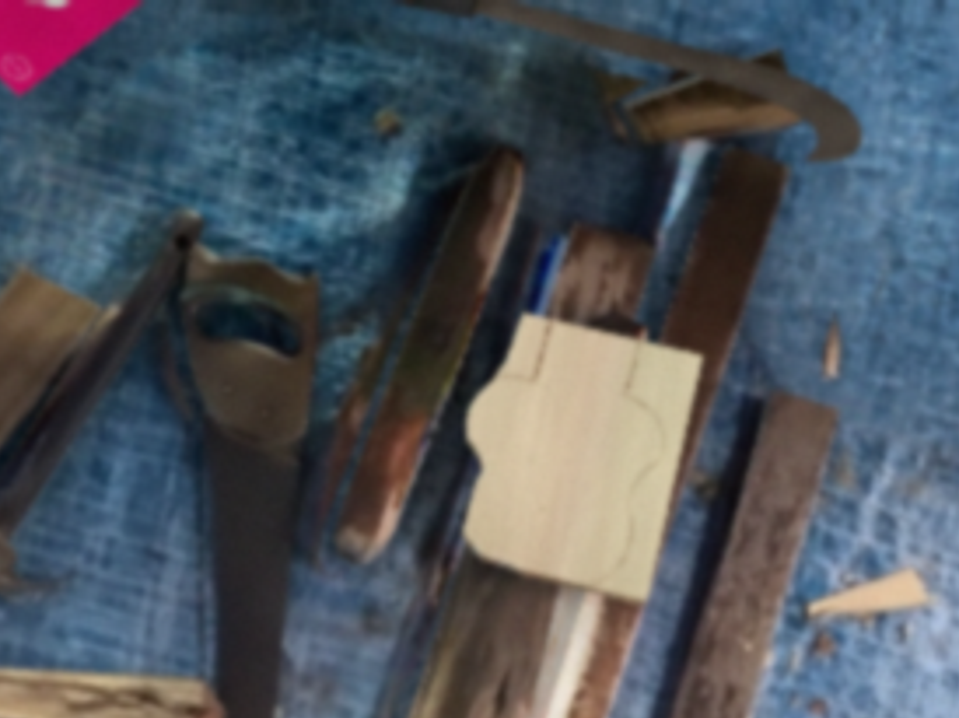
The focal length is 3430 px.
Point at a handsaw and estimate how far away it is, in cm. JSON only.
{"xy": [246, 432], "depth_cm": 236.3}
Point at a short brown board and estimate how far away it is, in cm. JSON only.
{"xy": [1, 348], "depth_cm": 237.5}
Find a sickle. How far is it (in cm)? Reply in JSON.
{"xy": [754, 78], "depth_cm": 221.8}
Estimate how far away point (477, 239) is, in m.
2.380
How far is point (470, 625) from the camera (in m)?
2.306
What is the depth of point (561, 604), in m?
2.308
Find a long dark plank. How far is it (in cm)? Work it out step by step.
Location: (715, 705)
Opposite edges: (690, 686), (762, 706)
Size in pixels = sqrt((762 - 690)^2 + (706 - 686)^2) = 75 px
Physical size: about 5.1 cm
Distance = focal length * physical size / size in pixels = 3430 * 5.1 / 75 = 233.2 cm
